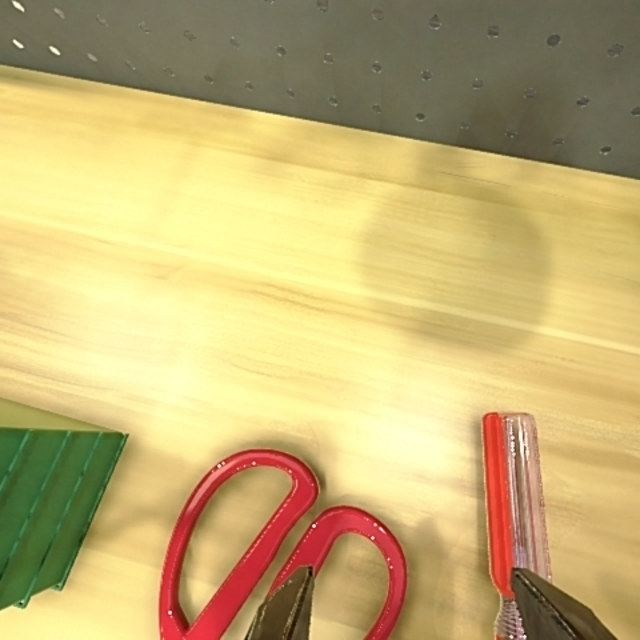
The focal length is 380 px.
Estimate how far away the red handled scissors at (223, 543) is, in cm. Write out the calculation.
True size ≈ 4.2 cm
Endpoints: (180, 514), (265, 572)
Size in the image = √((265 − 180)² + (572 − 514)²) = 103 px
Depth = focal length × true size / size in the image = 380 × 4.2 / 103 = 15.5 cm
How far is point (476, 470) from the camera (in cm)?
16.7
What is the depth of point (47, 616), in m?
0.15
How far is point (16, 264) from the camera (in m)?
0.20
